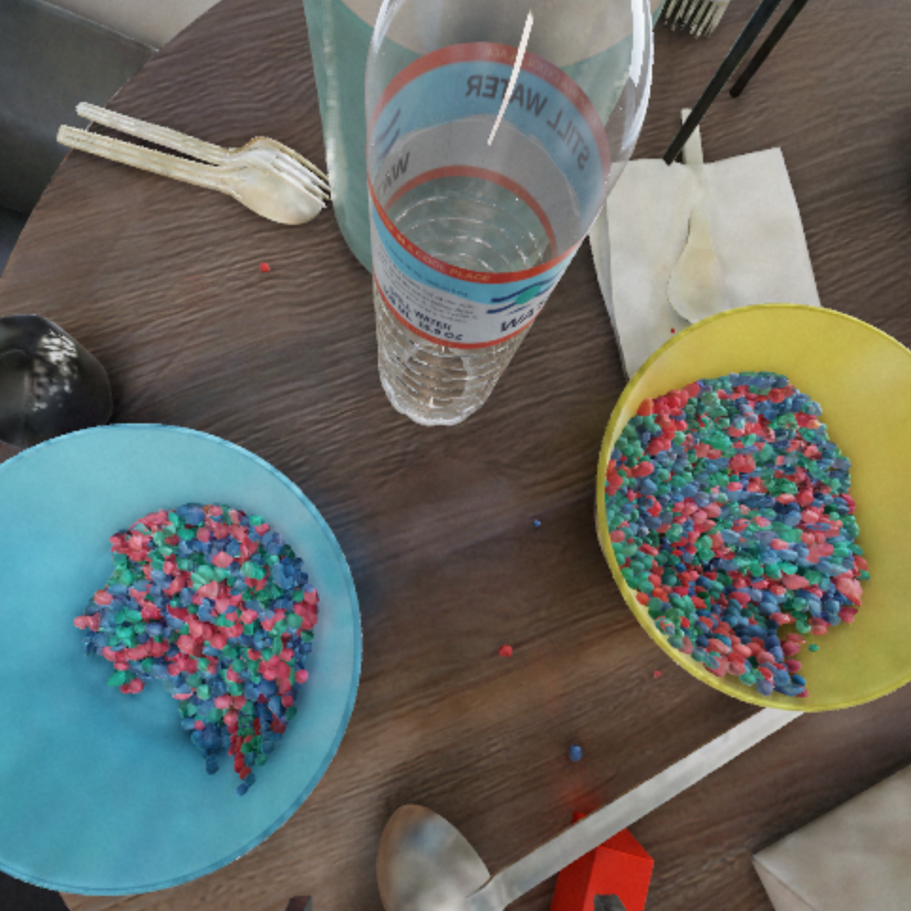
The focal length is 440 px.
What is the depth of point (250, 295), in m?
0.251
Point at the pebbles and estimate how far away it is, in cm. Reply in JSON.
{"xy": [223, 543], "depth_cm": 21.5}
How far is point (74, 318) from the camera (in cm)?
24.4
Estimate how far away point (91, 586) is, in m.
0.226
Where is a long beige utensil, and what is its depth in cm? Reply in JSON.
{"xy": [248, 182], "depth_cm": 24.8}
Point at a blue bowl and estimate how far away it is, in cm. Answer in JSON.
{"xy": [0, 658], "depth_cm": 19.3}
